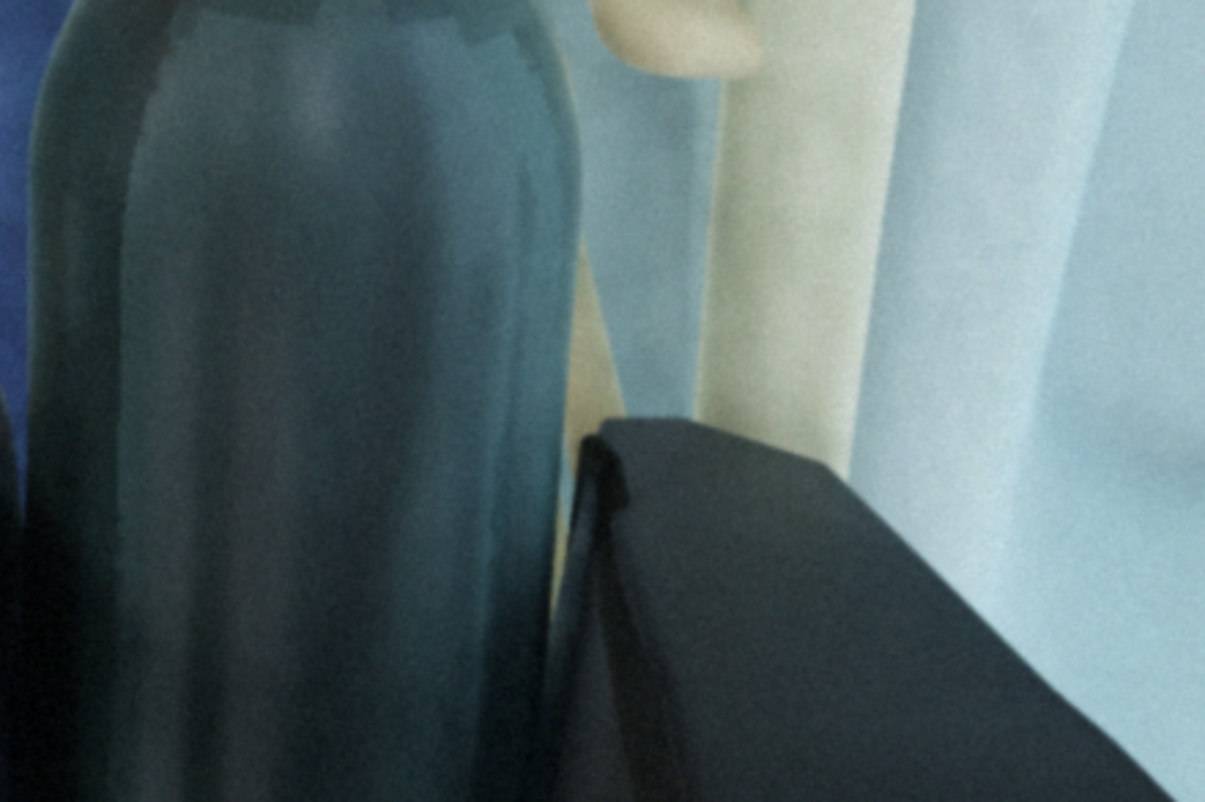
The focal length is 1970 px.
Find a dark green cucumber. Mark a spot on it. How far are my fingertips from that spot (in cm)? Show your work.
Where the fingertips would meet: pixel (282, 590), depth ≈ 9.7 cm
Dark green cucumber: pixel (250, 50), depth ≈ 6.8 cm
Ahead = object depth − fingertip depth = 6.8 − 9.7 = -2.9 cm
Right of the fingertips ≈ 0.0 cm
Down from the fingertips ≈ -2.2 cm
Total distance = √(ahead² + right² + down²) = √((-2.9)² + 0.0² + (-2.2)²) = 3.6 cm
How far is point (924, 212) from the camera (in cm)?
9.4
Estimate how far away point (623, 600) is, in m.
0.077
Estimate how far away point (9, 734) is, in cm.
8.7
